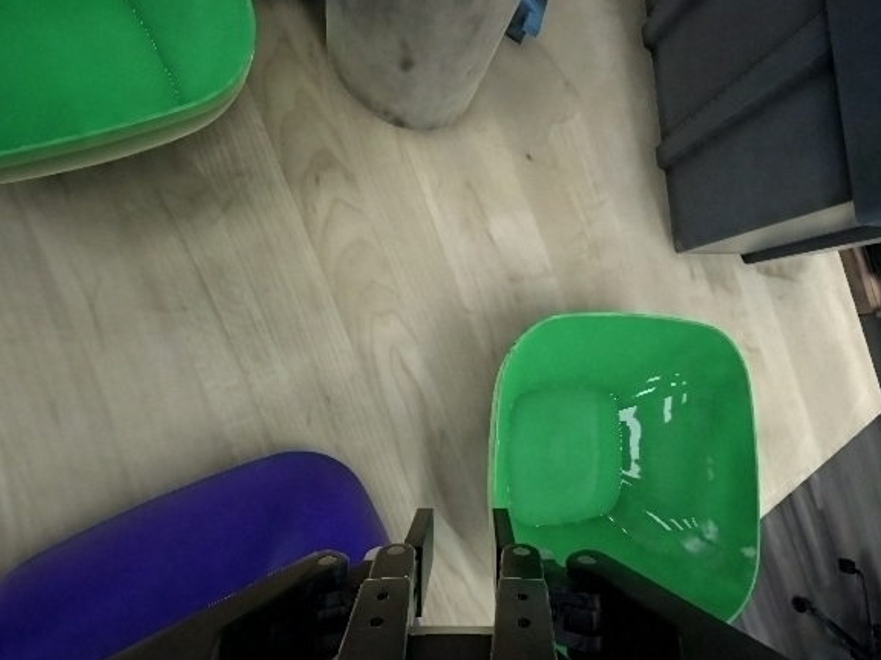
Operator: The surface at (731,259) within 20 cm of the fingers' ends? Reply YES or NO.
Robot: NO
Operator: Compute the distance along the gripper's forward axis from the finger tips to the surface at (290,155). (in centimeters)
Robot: Approximately 6.7 cm
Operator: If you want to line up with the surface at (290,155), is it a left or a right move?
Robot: Left
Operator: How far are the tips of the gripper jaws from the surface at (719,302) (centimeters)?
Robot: Approximately 35.4 cm
